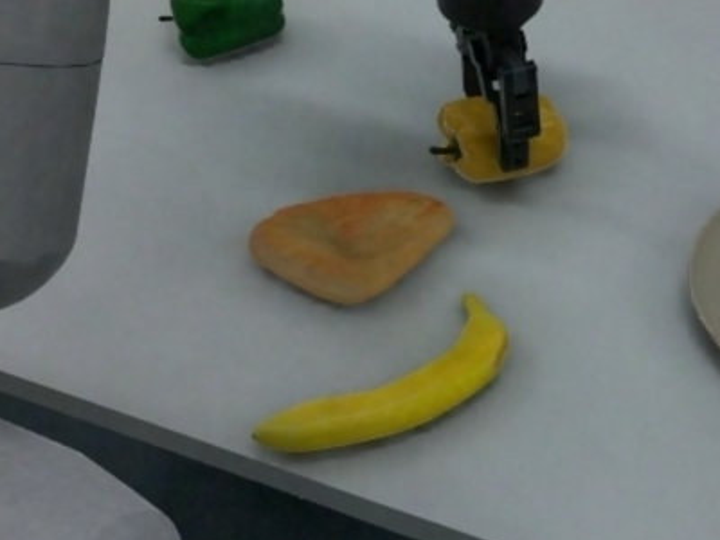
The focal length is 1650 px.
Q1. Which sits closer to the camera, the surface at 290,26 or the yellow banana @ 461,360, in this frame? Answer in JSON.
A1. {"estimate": "yellow banana @ 461,360"}

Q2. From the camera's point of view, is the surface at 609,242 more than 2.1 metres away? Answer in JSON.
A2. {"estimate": false}

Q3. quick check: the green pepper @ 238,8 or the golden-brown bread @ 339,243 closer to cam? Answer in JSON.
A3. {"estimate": "golden-brown bread"}

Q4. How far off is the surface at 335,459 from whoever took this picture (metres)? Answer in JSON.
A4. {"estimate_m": 1.06}

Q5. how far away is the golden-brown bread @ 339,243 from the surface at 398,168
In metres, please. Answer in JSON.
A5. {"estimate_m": 0.13}

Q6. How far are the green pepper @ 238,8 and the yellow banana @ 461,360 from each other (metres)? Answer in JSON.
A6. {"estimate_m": 0.42}

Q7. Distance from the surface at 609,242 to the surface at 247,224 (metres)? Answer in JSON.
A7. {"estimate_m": 0.27}

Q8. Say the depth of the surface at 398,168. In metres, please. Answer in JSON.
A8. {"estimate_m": 1.27}

